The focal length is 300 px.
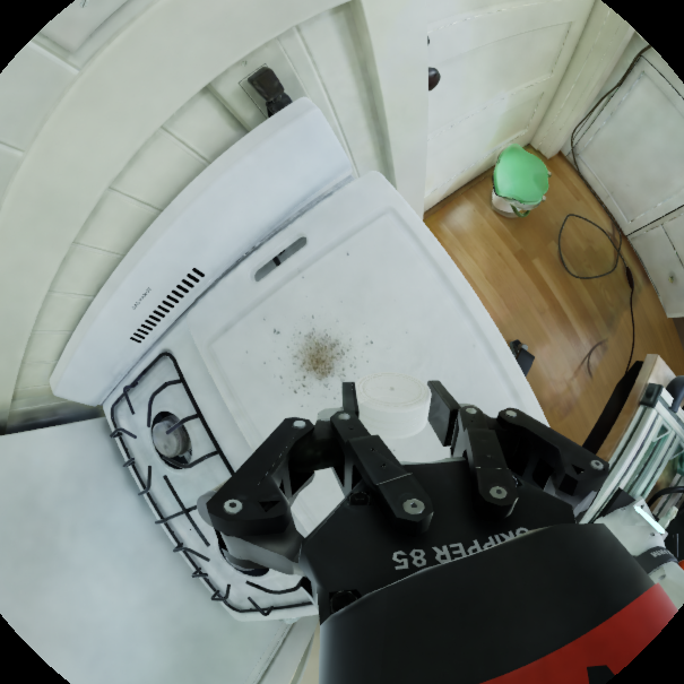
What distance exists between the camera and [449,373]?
264mm

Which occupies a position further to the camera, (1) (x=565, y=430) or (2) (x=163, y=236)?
(1) (x=565, y=430)

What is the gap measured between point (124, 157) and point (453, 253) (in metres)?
1.20

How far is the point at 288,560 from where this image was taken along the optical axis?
62 mm

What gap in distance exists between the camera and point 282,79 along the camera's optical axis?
0.731 ft

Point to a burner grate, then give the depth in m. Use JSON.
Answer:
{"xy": [182, 512], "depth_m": 0.364}

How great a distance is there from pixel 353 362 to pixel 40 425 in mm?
751

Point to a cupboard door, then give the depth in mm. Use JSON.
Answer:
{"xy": [617, 157], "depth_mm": 696}

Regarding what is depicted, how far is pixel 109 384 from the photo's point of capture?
0.41 m

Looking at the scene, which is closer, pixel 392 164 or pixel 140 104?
pixel 140 104

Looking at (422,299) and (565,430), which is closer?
(422,299)

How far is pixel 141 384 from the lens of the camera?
0.43 metres

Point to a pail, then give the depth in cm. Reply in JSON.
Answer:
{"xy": [526, 170], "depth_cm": 85.4}

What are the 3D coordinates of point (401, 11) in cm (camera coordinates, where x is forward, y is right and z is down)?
(17.3, 6.6, -35.6)

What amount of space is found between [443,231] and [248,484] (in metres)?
1.29

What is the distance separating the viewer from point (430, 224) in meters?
1.18

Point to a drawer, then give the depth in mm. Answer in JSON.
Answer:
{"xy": [656, 259], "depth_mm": 796}

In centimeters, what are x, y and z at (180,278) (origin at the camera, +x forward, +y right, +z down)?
(32.9, -20.1, -7.9)

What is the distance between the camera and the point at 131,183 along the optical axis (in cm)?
23.2

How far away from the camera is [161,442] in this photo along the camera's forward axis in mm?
409

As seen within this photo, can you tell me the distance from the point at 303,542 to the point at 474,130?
111.1 cm
